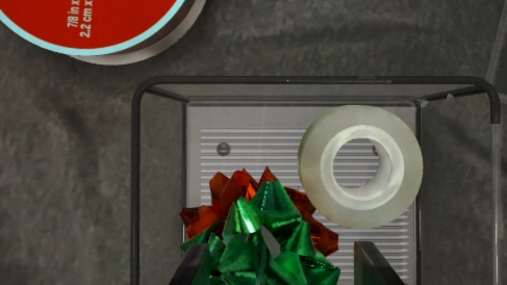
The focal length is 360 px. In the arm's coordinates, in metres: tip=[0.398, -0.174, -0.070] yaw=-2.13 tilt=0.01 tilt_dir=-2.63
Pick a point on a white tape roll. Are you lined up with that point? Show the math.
White tape roll: pixel (399, 147)
Spot straight below the gripper: (280, 251)
Error right in the picture ~ 0.053 m
Error up in the picture ~ 0.041 m
Picture right, in the arm's axes = (cos(yaw), sin(yaw)) = (cos(-2.13), sin(-2.13)) = (-0.531, -0.848)
Picture up, in the arm's axes = (-sin(yaw), cos(yaw)) = (0.848, -0.531)
Move = error right * picture right + error up * picture up = 0.053 * (-0.531, -0.848) + 0.041 * (0.848, -0.531) = (0.007, -0.067) m
Goal = tip + move = (0.398, -0.174) + (0.007, -0.067) = (0.405, -0.241) m
Distance to move = sqrt(0.007**2 + (-0.067)**2) = 0.067 m
Lined up (within 0.02 m)? 0.067 >= 0.02, so no
